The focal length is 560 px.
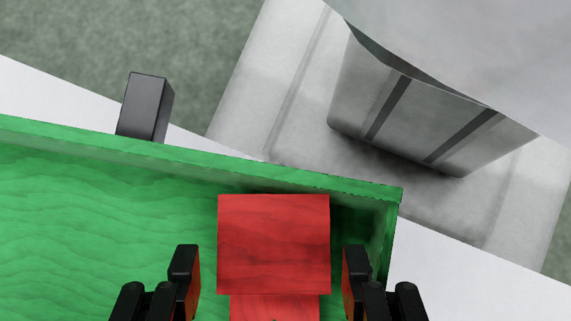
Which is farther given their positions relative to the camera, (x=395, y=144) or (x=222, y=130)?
(x=222, y=130)

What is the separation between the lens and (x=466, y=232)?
2.295 ft

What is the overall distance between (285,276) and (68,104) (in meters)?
0.292

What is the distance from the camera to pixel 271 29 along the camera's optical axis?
79.1 centimetres

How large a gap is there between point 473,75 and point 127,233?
207mm

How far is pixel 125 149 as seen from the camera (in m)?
0.215

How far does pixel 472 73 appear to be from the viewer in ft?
0.208

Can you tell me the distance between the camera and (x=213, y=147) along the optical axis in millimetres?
428

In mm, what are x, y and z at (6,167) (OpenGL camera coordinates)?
(-126, -3, -251)

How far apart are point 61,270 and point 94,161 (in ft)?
0.164

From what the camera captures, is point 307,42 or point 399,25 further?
point 307,42

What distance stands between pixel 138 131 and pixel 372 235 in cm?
10.8

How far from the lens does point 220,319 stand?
9.36 inches

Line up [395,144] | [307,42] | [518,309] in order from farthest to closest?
1. [307,42]
2. [395,144]
3. [518,309]

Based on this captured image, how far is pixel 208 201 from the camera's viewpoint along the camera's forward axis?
9.77 inches

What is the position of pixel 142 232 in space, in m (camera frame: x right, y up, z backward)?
(-0.063, -0.032, -0.245)

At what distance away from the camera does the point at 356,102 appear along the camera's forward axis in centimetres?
59.2
